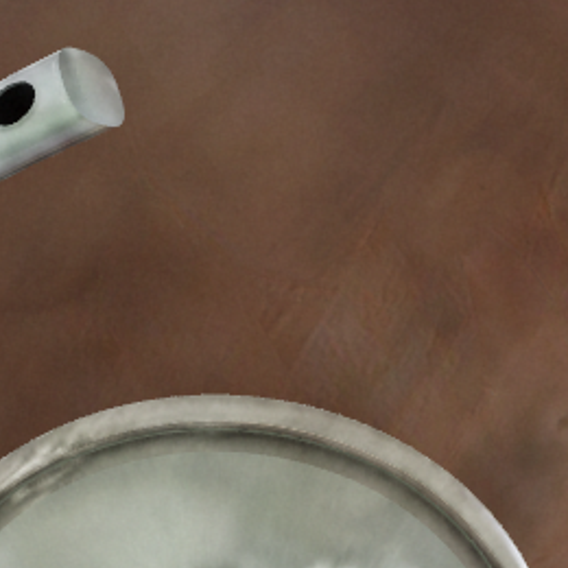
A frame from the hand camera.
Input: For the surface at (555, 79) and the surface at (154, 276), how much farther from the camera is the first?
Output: around 0.04 m
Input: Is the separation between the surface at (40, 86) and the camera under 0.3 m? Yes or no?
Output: yes
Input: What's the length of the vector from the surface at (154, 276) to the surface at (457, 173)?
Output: around 0.13 m
